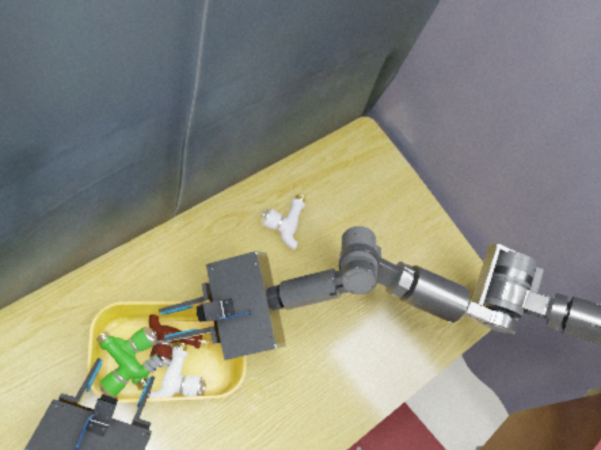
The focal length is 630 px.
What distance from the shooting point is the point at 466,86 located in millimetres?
1104

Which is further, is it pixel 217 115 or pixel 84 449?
pixel 217 115

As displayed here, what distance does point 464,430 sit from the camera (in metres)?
1.90

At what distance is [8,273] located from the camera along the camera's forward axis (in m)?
0.90

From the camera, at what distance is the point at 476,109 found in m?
1.11

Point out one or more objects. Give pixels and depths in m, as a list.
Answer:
- green faucet (122, 373): 1.009 m

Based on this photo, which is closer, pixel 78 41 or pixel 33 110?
pixel 78 41

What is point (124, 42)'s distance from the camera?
0.65 meters

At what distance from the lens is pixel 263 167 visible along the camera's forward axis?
126.2 centimetres

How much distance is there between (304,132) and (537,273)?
1.702 ft

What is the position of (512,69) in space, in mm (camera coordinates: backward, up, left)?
(-1003, 251, -342)

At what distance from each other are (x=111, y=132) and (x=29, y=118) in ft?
0.44

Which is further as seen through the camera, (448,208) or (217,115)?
(448,208)

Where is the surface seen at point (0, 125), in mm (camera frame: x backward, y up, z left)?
(-645, 98, 295)

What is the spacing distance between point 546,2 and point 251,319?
62.3 cm

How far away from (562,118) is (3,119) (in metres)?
0.78

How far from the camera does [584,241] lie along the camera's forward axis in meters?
1.06

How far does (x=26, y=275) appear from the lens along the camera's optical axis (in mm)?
977
